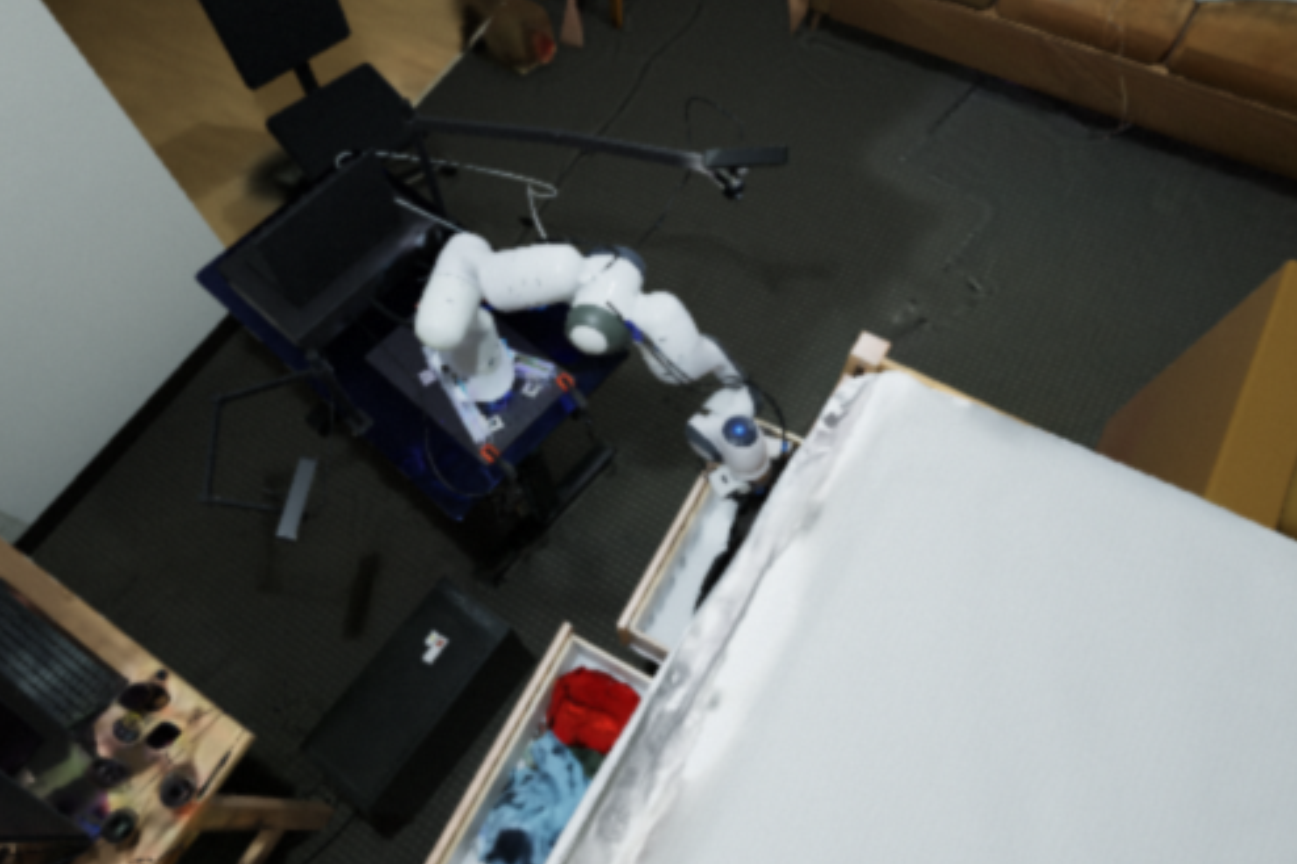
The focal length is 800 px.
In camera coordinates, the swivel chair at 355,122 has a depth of 2.78 m.
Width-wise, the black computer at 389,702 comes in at 0.54 m.
